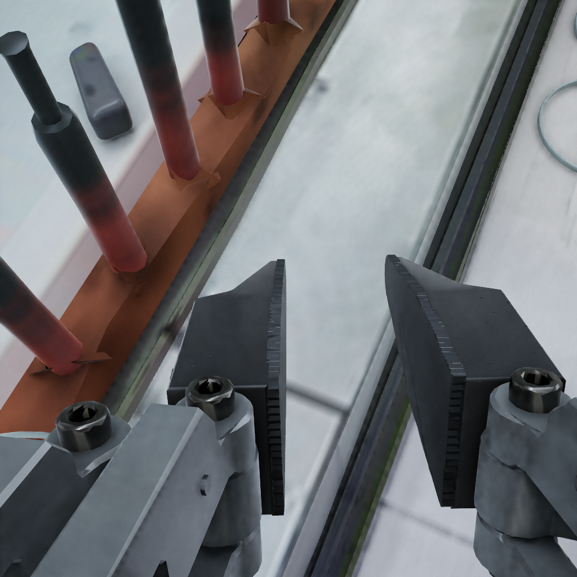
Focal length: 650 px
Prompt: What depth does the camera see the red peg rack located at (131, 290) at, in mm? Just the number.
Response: 283

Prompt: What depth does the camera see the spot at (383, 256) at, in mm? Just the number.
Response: 320

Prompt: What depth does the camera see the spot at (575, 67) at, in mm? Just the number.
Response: 607

